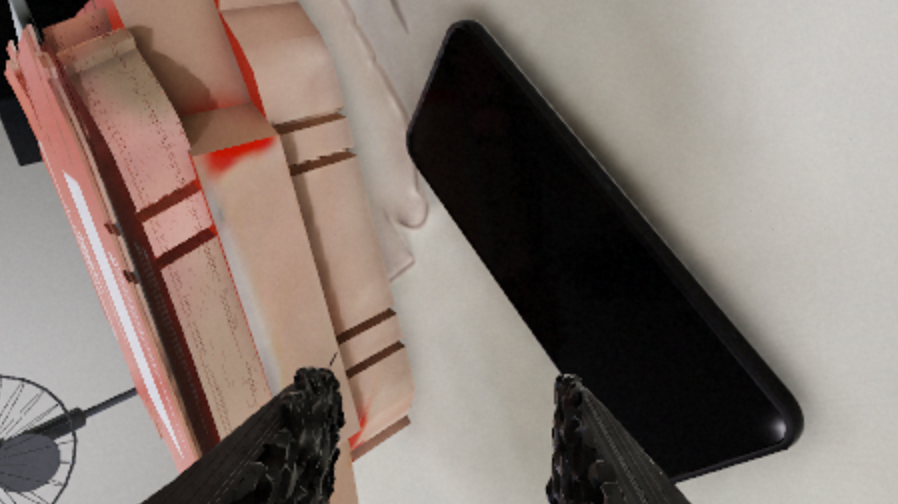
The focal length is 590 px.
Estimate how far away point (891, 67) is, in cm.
11.8
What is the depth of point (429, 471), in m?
0.38
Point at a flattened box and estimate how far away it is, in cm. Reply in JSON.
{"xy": [177, 411], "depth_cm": 25.2}
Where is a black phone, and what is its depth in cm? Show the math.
Position in the image: (651, 311)
Edges: (425, 84), (743, 463)
Apparent span = √((743 − 425)² + (463 − 84)²) = 495 px
Actual span ≈ 16.3 cm
Depth = focal length × actual span / apparent span = 590 × 16.3 / 495 = 19.4 cm
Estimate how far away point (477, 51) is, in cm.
20.2
